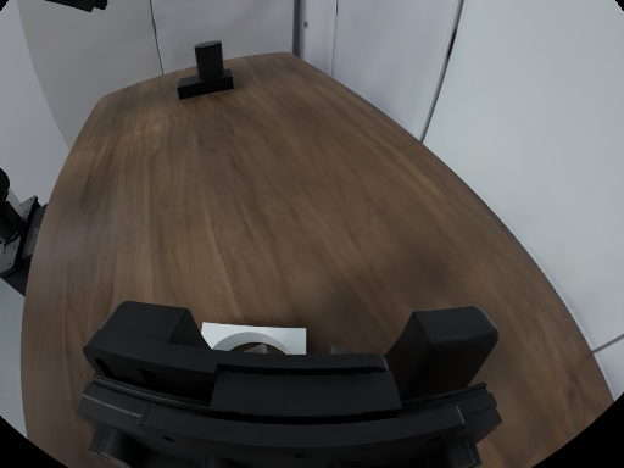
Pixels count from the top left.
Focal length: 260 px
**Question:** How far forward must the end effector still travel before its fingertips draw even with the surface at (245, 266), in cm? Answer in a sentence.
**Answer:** The surface at (245, 266) lies ahead of the gripper tips, along the gripper axis, by 8.7cm.

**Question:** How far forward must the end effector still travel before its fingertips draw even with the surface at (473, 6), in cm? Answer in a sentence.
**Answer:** The surface at (473, 6) lies ahead of the gripper tips, along the gripper axis, by 17.4cm.

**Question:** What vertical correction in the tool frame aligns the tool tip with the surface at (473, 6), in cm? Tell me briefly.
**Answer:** It's 29.8cm up.

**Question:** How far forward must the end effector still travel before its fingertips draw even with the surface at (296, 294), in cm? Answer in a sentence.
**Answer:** The surface at (296, 294) lies ahead of the gripper tips, along the gripper axis, by 6.4cm.

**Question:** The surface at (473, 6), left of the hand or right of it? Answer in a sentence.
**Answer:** The lateral correction needed for the surface at (473, 6) is to the right.

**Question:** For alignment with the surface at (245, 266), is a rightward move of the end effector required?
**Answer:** No

